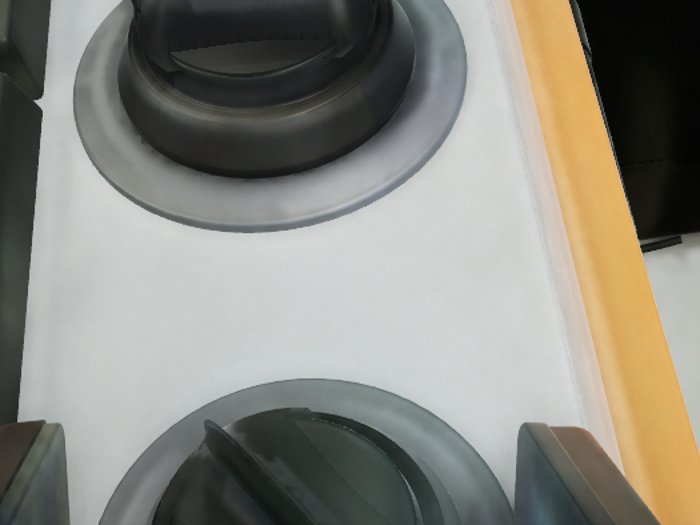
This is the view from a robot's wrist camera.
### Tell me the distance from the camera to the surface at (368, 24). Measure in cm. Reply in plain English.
Its depth is about 16.2 centimeters.

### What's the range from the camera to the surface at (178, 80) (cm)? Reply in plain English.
I'd say 16.2 centimeters.

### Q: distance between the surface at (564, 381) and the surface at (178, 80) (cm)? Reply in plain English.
About 6.6 centimeters, straight-line.

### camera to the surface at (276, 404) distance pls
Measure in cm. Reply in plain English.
That's 14.3 centimeters.

